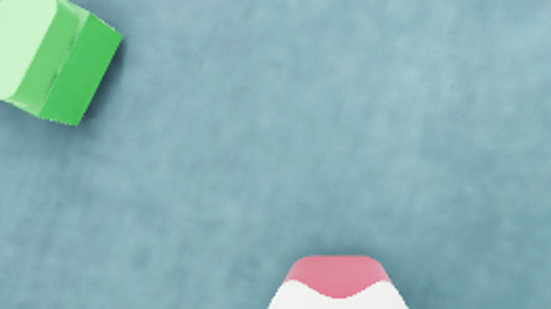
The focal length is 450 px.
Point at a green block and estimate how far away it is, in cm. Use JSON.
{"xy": [28, 67], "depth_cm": 22.0}
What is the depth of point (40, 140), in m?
0.277
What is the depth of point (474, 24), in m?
0.277
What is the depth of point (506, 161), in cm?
27.5
